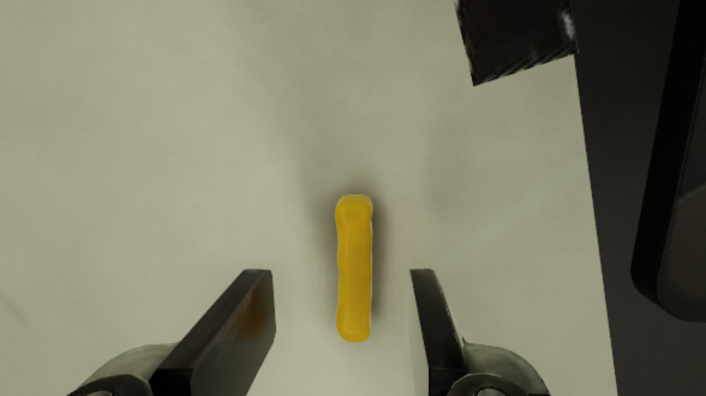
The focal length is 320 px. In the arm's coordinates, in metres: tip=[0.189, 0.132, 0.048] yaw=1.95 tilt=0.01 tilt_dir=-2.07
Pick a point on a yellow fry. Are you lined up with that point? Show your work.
Yellow fry: at (354, 319)
Spot straight below the gripper: (346, 270)
Offset right in the image ≈ 0.002 m
Offset up in the image ≈ -0.018 m
Image right, in the arm's axes = (cos(yaw), sin(yaw)) = (cos(1.95), sin(1.95)) = (-0.370, 0.929)
Image up, in the arm's axes = (-sin(yaw), cos(yaw)) = (-0.929, -0.370)
Move = offset right · image right + offset up · image up = 0.002 · (-0.370, 0.929) + (-0.018) · (-0.929, -0.370) = (0.016, 0.009) m
Target = tip + move = (0.189, 0.132) + (0.016, 0.009) = (0.205, 0.141) m
Length of the move = √(0.016² + 0.009²) = 0.018 m
Lined up (within 0.02 m)? 0.018 < 0.02, so yes
